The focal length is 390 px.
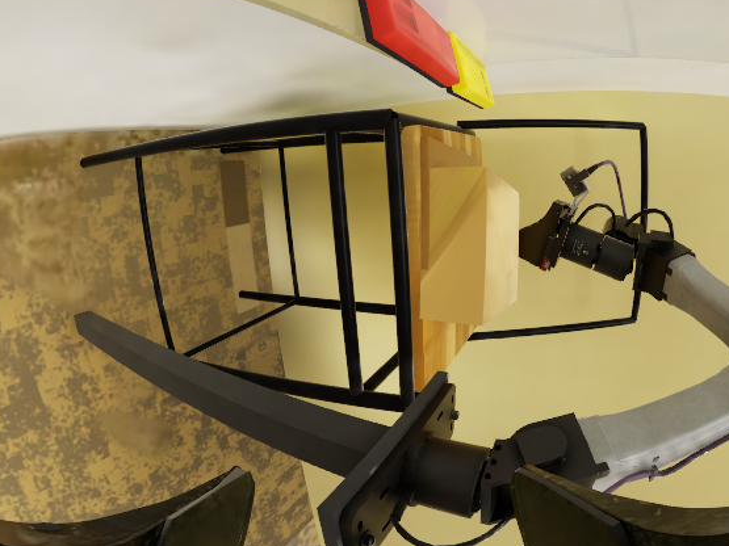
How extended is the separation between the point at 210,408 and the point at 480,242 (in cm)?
35.6

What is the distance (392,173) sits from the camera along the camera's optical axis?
1.274ft

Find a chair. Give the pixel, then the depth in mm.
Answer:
(431, 347), 467 mm

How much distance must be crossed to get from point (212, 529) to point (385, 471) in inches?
8.07

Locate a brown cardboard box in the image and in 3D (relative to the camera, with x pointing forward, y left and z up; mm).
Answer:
(463, 267), at (393, -101, 6)

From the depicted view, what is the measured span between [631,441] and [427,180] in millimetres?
316

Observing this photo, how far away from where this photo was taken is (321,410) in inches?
14.54

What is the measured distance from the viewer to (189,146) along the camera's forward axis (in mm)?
503

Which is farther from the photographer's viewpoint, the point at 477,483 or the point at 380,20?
the point at 477,483

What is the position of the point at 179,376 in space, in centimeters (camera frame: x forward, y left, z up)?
(44.1, 23.2, -13.1)

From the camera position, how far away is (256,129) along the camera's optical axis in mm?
441

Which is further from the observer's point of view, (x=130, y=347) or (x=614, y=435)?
(x=130, y=347)

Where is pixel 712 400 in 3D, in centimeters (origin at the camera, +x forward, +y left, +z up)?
(23.1, -30.2, -11.5)

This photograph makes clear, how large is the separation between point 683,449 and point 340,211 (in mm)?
416

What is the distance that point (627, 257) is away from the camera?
46.3 centimetres

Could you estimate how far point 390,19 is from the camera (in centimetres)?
21.7

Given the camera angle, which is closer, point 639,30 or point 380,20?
point 380,20

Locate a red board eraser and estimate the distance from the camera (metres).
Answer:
(401, 13), 0.229 metres

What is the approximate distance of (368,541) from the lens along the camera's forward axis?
22.7 centimetres

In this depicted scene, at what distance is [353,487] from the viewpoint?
0.239 m
